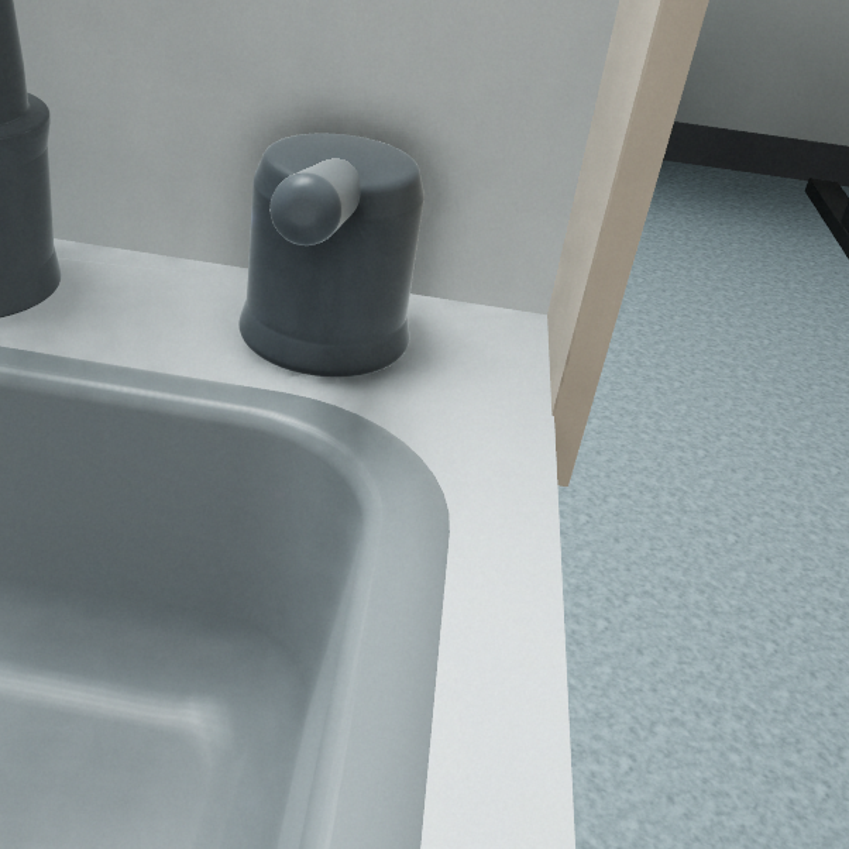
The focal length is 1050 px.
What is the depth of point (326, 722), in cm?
14.4
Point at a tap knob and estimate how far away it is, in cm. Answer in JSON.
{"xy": [337, 222], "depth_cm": 17.2}
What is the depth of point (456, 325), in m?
0.249
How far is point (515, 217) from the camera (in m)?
0.247
